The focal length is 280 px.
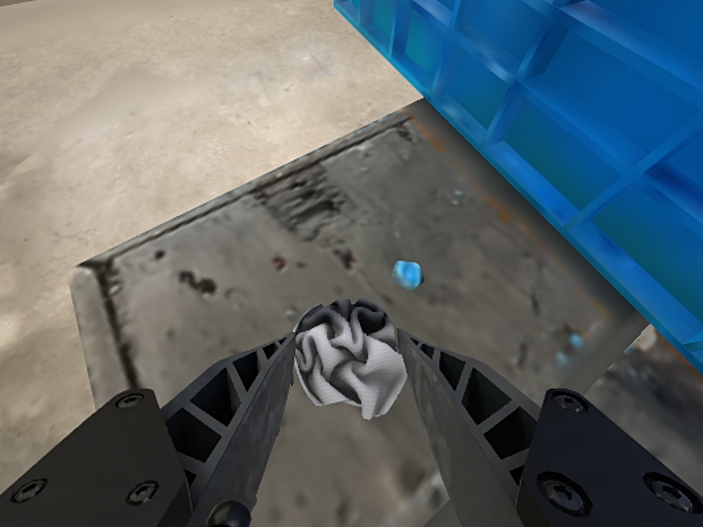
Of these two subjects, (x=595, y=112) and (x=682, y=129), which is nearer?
(x=682, y=129)

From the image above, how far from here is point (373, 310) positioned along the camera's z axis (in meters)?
0.12

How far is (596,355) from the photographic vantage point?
0.14 m

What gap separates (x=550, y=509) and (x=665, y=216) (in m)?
0.14

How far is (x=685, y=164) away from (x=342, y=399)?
0.512ft

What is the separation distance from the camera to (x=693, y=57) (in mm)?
98

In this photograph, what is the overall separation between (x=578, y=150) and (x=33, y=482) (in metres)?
0.20

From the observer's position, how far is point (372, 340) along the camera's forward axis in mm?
112

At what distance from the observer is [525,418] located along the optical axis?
6.3 centimetres

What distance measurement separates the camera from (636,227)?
0.13 metres

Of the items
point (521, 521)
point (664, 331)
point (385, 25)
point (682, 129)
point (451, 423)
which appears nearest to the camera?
point (521, 521)

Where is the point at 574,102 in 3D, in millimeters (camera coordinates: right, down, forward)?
(100, -73, 131)

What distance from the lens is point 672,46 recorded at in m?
0.10

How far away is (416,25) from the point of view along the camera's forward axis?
197 millimetres

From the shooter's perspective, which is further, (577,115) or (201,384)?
(577,115)

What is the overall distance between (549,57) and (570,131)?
0.04 m

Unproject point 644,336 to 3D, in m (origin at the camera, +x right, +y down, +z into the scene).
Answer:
(0.126, 0.032, 0.126)
